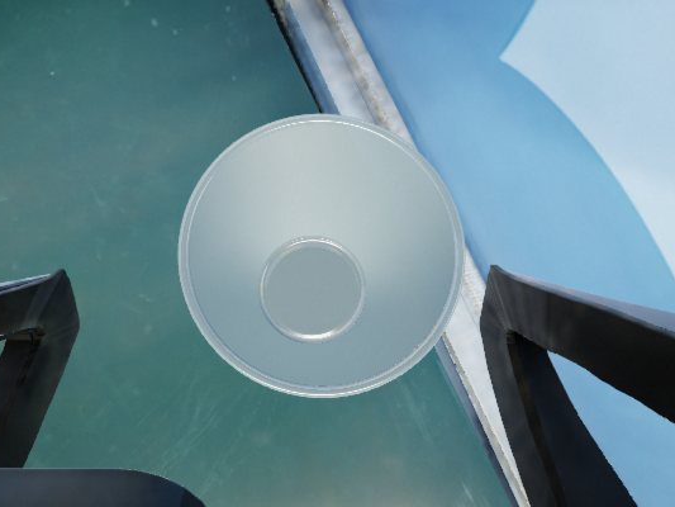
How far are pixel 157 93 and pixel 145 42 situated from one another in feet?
0.116

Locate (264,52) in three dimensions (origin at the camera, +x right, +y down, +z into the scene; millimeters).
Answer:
(-47, -126, 294)

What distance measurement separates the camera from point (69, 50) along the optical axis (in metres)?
0.284

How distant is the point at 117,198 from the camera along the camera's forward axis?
27.2 centimetres

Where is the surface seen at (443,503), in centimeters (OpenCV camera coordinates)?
(5.7, 13.6, 25.9)

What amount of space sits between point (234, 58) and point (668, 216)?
0.795 feet

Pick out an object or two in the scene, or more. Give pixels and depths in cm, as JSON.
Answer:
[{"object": "tall pale blue glass", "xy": [269, 240], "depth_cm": 24.1}]

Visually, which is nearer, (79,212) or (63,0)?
(79,212)

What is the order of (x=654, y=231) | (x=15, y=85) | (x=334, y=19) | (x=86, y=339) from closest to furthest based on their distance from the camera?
(x=654, y=231) < (x=86, y=339) < (x=15, y=85) < (x=334, y=19)

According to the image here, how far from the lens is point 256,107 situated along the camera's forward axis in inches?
11.32

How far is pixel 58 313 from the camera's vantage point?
99 mm

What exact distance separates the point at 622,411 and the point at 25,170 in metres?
0.361

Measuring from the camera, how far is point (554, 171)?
0.226 m

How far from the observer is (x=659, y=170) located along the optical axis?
0.170 metres

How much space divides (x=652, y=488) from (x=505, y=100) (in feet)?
0.722

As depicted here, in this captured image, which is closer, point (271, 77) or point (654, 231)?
point (654, 231)

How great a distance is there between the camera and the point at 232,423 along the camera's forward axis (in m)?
0.257

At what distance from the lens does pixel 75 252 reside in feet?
0.869
